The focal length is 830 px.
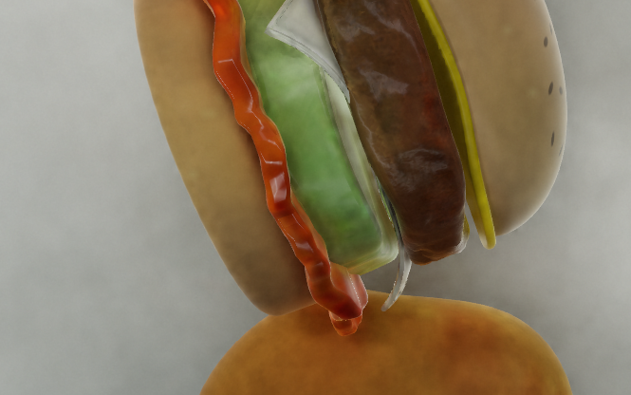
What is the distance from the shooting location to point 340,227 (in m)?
0.126

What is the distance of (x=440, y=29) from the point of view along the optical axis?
118mm

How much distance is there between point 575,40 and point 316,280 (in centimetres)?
8.7

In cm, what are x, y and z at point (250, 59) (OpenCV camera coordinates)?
(-0.9, -2.0, 11.9)

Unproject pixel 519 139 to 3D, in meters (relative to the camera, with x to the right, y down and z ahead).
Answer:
(0.031, -0.009, 0.123)

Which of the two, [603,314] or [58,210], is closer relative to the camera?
[603,314]

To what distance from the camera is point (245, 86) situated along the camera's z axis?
4.55 inches

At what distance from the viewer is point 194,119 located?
0.119m

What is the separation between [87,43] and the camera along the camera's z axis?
0.201 meters

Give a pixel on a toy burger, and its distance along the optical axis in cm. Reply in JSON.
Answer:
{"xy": [288, 167], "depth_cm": 11.9}

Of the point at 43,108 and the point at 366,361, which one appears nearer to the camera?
the point at 366,361

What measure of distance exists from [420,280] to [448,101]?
0.090m

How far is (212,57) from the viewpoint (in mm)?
120

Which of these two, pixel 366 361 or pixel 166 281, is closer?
pixel 366 361

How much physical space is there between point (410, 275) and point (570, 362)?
0.048m

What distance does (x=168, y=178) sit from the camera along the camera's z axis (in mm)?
213

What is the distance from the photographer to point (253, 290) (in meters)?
0.130
